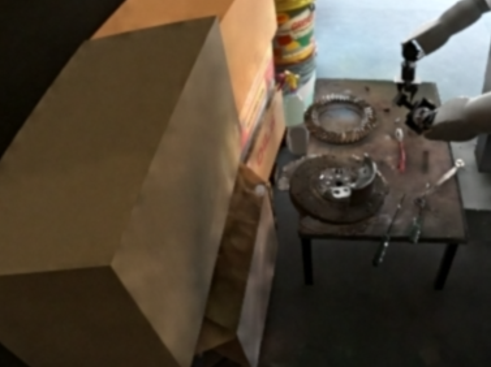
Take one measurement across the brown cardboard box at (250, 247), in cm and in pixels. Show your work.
Real size ≈ 50.3 cm
Endpoints: (225, 356), (267, 180)
Size in the image = √((267 − 225)² + (356 − 180)²) = 181 px
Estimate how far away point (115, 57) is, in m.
1.005
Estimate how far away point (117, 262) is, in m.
0.655
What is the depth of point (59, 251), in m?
0.663
